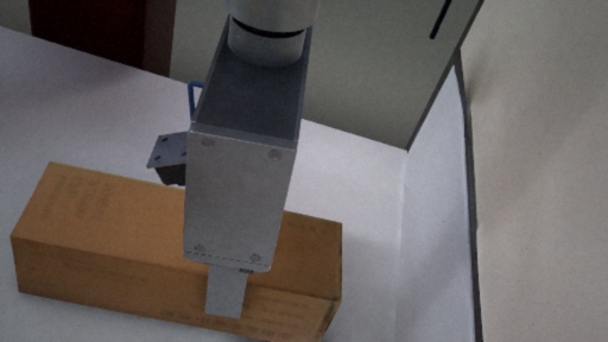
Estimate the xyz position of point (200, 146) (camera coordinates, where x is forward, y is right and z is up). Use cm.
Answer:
(22.7, -4.2, 1.0)

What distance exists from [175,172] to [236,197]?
0.089 m

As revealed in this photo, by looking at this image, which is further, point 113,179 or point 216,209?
point 113,179

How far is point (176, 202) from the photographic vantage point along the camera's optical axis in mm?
387

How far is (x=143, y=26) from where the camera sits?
64.7 cm

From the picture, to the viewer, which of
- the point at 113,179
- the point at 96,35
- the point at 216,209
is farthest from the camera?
the point at 96,35

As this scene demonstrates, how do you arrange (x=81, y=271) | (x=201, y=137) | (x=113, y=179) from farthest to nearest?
(x=113, y=179)
(x=81, y=271)
(x=201, y=137)

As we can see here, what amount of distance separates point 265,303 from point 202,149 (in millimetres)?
170

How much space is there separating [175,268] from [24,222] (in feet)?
0.316

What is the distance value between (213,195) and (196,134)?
3.4cm

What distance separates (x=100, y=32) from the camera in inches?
25.59

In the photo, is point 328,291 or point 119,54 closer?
point 328,291

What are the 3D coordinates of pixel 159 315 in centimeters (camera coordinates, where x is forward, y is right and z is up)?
(38.7, -9.8, -9.8)

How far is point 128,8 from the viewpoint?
62.3 cm

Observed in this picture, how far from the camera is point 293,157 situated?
8.94 inches

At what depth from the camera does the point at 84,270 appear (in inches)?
14.08

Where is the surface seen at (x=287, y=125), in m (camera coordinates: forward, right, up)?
(0.235, -0.007, 0.019)

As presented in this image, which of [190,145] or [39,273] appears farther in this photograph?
[39,273]

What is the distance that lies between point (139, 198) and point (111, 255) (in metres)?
0.049

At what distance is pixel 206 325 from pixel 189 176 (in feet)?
0.614

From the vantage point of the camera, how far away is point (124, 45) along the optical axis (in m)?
0.656

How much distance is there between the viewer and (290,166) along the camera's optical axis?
23.1cm

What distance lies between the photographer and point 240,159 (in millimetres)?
230
